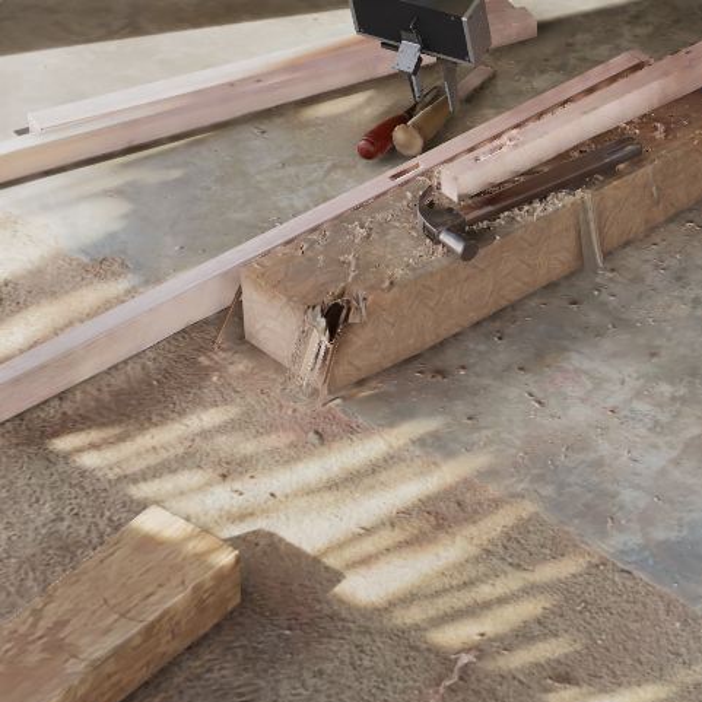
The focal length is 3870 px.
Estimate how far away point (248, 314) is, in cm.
431.0
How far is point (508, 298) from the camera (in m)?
4.377
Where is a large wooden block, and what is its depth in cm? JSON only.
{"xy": [377, 276], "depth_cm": 425.9}
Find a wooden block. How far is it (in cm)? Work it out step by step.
Position in the image: (50, 672)
Opposite edges: (52, 585), (136, 688)
Apparent size = sqrt((136 - 52)^2 + (688 - 585)^2) = 133 px
Physical size ≈ 13.9 cm
Distance = focal length * physical size / apparent size = 3870 * 13.9 / 133 = 404.5 cm
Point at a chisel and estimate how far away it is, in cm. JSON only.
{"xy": [405, 136], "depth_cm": 463.0}
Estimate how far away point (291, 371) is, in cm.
423.1
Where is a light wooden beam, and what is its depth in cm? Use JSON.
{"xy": [549, 140], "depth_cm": 445.0}
